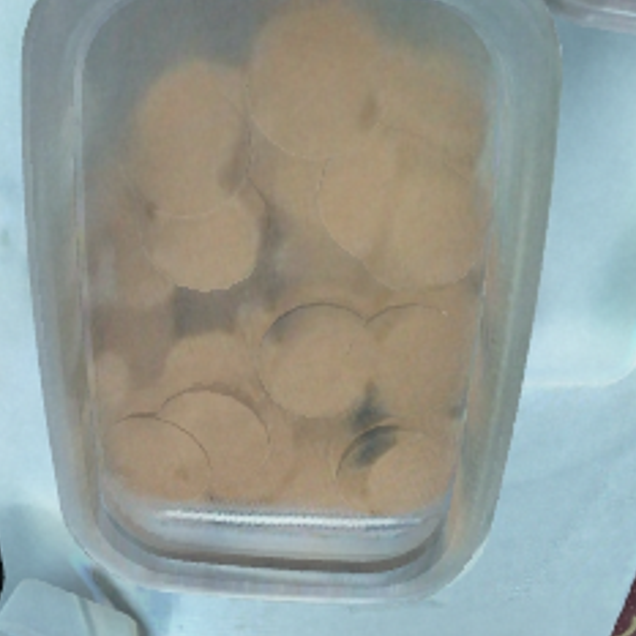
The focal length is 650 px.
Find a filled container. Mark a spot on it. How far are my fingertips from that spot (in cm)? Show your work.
Where the fingertips would meet: pixel (332, 545), depth ≈ 7.5 cm
Filled container: pixel (326, 151), depth ≈ 9.1 cm
Ahead = object depth - fingertip depth = 9.1 - 7.5 = 1.6 cm
Right of the fingertips ≈ 0.0 cm
Down from the fingertips ≈ -5.1 cm
Straight-line distance = √(ahead² + right² + down²) = √(1.6² + 0.0² + (-5.1)²) = 5.3 cm
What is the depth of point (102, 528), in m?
0.108
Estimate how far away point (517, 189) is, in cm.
8.7
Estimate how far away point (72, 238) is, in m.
0.095
